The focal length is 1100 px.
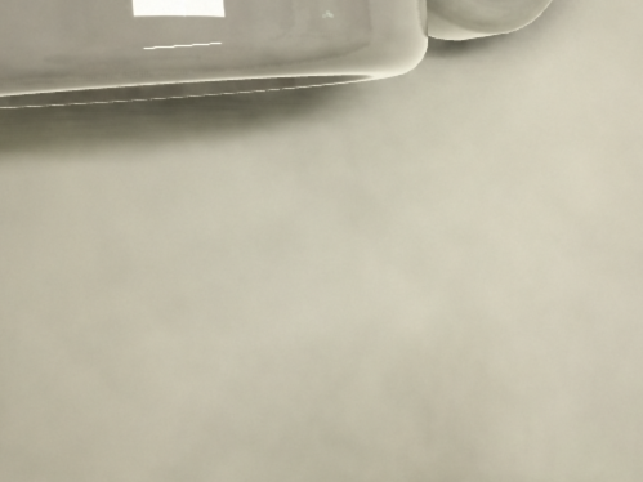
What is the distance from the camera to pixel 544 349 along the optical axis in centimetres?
21.1

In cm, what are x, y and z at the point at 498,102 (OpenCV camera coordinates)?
(3.3, -2.6, 20.6)

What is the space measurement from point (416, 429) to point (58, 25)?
120mm

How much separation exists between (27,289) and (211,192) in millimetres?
39

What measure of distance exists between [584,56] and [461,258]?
0.044m

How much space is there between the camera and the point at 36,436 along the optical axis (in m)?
0.207

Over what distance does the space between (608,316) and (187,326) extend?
80 millimetres

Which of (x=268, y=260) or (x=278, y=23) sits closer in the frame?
(x=278, y=23)

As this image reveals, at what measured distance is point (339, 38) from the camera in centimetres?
13.0

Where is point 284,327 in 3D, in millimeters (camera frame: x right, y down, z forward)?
(-7, 16, 208)

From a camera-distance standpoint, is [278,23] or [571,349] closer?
[278,23]

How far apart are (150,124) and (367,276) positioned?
49 mm

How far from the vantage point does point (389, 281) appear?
0.683ft

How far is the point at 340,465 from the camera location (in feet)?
0.694

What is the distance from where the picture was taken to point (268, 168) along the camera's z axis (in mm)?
204

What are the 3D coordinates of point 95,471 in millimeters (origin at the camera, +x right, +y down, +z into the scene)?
(-43, 43, 209)

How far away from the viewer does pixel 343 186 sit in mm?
206

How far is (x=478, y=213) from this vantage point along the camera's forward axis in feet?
0.681

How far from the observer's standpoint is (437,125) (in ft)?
0.674
